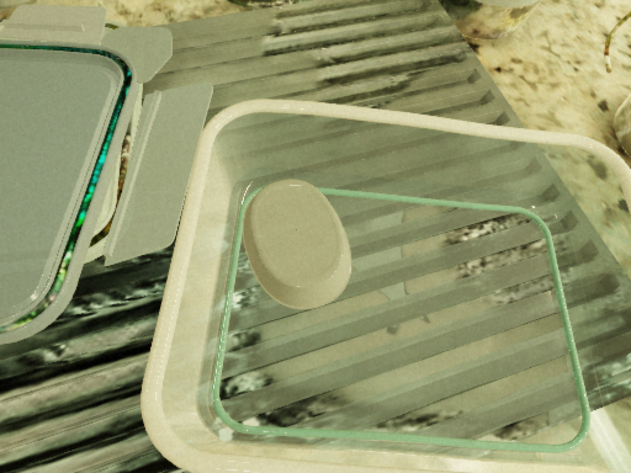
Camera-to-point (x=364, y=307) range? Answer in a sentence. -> The scene depth at point (x=364, y=307) is 216 mm.
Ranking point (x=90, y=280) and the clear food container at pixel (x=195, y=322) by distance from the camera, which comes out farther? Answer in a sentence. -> Of point (x=90, y=280) and the clear food container at pixel (x=195, y=322), the camera is farther from point (x=90, y=280).
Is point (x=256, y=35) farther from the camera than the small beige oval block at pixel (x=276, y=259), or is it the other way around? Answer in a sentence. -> Between point (x=256, y=35) and the small beige oval block at pixel (x=276, y=259), the greater distance from the camera belongs to point (x=256, y=35).
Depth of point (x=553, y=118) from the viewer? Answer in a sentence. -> The range from the camera to point (x=553, y=118) is 310 mm.
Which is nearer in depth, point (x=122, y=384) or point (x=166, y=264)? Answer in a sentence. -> Depth-wise, of point (x=122, y=384) and point (x=166, y=264), the nearer is point (x=122, y=384).
